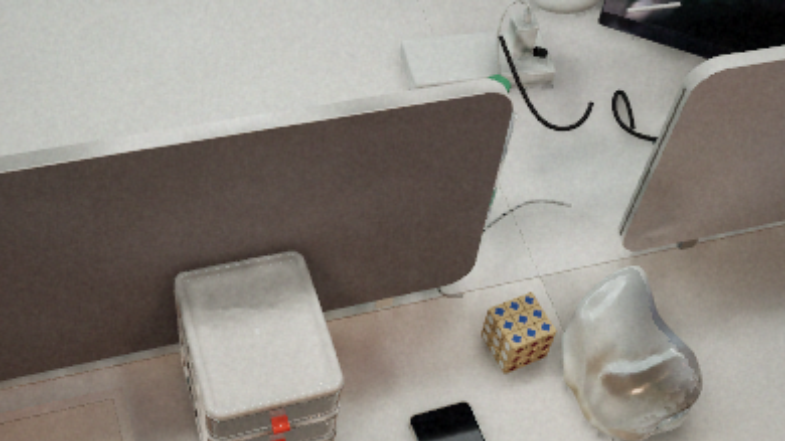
- the puzzle cube at pixel <502, 331> camera distance: 1.31 metres.
- the puzzle cube at pixel <502, 331> width across: 0.08 metres.
